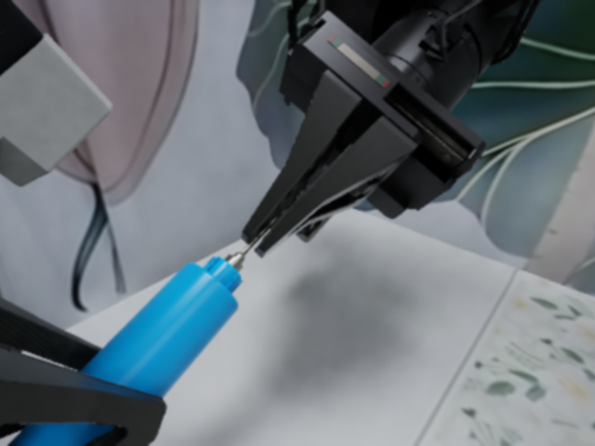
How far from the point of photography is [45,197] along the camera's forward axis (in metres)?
0.28

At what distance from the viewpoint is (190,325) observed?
150 millimetres

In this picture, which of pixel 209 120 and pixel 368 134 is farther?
pixel 209 120

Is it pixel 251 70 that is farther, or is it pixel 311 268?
pixel 311 268

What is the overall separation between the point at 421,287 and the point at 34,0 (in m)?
0.35

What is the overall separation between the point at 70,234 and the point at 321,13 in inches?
9.29

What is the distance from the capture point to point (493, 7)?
0.695ft

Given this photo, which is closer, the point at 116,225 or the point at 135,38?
the point at 135,38

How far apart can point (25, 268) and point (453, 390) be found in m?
0.29

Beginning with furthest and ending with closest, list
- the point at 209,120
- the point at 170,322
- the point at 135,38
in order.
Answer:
the point at 209,120, the point at 135,38, the point at 170,322

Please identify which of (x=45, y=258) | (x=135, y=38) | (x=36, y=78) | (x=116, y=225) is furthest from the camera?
(x=116, y=225)

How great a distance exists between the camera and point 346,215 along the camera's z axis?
1.550 ft

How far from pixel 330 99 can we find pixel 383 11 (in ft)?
0.39

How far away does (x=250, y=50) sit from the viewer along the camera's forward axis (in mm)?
343

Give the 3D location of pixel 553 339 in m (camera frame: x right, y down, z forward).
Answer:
(0.197, 0.089, 0.312)

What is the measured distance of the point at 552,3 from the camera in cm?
33.5

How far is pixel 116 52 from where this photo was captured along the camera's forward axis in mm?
255

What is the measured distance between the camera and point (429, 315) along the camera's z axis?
1.074ft

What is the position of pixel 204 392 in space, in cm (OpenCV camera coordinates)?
(-5.9, 10.6, 25.2)

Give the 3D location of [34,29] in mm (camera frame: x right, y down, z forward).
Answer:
(-59, -43, 89)

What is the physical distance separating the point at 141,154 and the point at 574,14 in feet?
1.18

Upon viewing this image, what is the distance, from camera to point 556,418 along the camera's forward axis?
25.1cm

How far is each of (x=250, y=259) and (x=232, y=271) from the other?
0.707 feet
